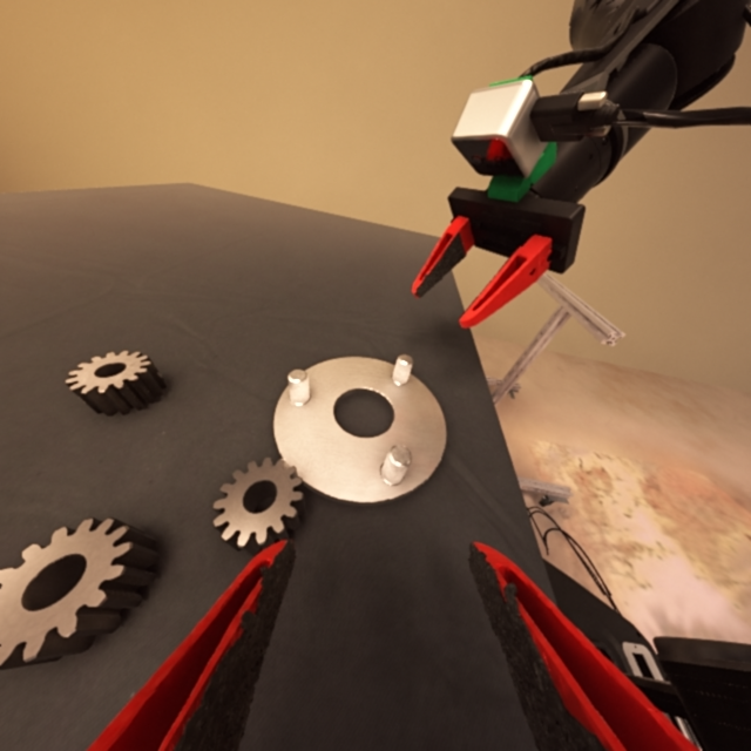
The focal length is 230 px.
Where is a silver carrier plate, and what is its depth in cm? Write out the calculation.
Position in the image: (414, 455)
Edge pixels: (274, 435), (445, 427)
Size in the image = sqrt((445 - 274)^2 + (435 - 427)^2) = 171 px
Physical size ≈ 13.1 cm
Depth = focal length * physical size / size in the image = 230 * 13.1 / 171 = 17.6 cm
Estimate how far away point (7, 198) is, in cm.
41.8
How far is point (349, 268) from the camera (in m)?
0.437
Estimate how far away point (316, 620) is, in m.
0.105
